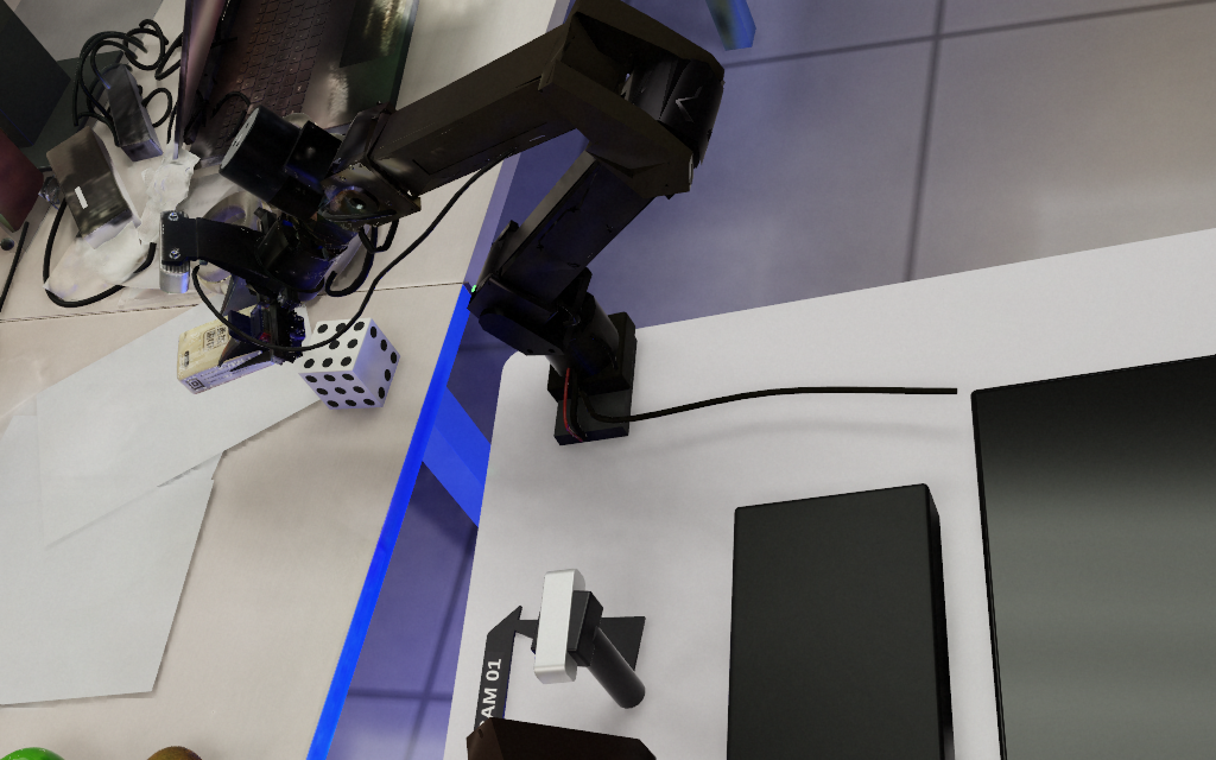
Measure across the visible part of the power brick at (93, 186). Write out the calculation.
Actual size ≈ 6.4 cm
Edges: (65, 200), (118, 174)
Size in pixels = sqrt((118 - 65)^2 + (200 - 174)^2) = 59 px
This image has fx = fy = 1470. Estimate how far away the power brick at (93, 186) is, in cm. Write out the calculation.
Distance from the camera = focal length * actual size / size in pixels = 1470 * 6.4 / 59 = 159.5 cm
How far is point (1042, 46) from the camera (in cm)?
233.0
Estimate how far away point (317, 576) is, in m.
1.22
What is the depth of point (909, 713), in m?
0.92
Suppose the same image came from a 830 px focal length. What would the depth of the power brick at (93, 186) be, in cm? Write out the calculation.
Distance from the camera = focal length * actual size / size in pixels = 830 * 6.4 / 59 = 90.0 cm
